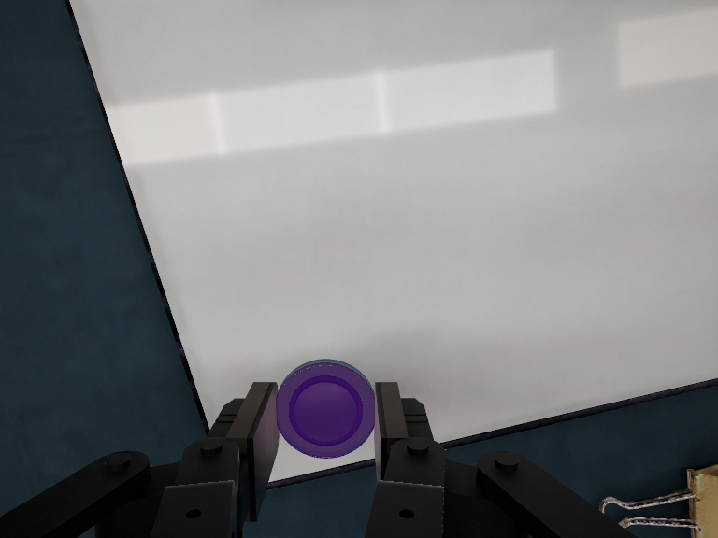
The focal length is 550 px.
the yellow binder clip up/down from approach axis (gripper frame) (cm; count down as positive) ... 6.8
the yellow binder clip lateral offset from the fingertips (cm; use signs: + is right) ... 14.9
